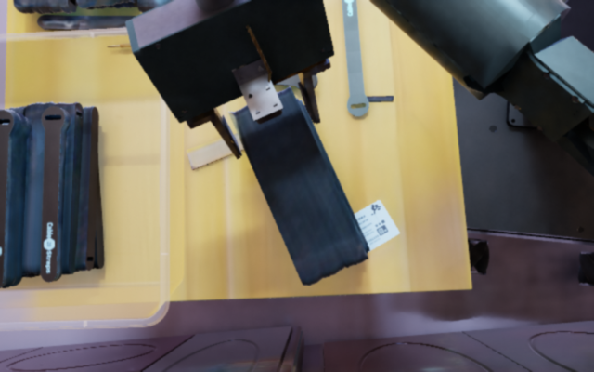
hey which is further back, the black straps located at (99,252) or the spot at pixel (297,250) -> The black straps located at (99,252)
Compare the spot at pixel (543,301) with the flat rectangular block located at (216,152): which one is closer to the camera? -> The flat rectangular block located at (216,152)
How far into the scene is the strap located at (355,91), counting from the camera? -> 0.629 m
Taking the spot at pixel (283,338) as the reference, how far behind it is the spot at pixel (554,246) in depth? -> 0.179 m
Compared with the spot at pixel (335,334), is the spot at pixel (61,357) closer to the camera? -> Yep
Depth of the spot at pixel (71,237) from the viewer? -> 0.566 m
